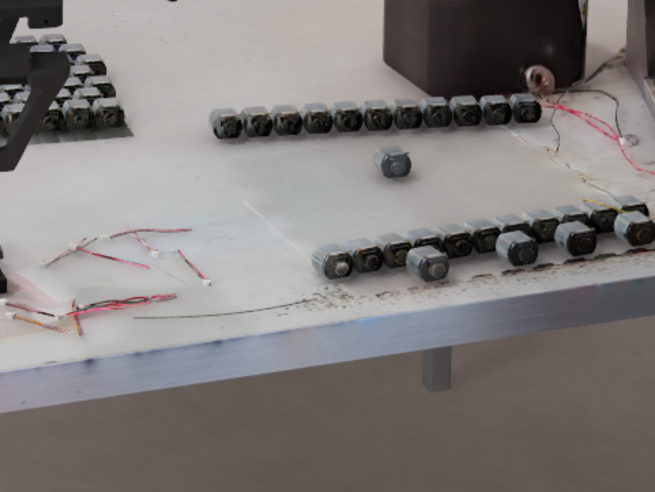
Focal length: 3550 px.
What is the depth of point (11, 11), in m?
1.895
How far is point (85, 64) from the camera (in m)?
2.377
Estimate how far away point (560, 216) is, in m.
2.119
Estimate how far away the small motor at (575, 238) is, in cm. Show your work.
Real size ≈ 2.5 cm
Edges: (554, 238), (596, 238)
Apparent size = 596 - 554 = 42 px
Distance from the camera = focal length * real size / apparent size = 3550 * 2.5 / 42 = 211.3 cm
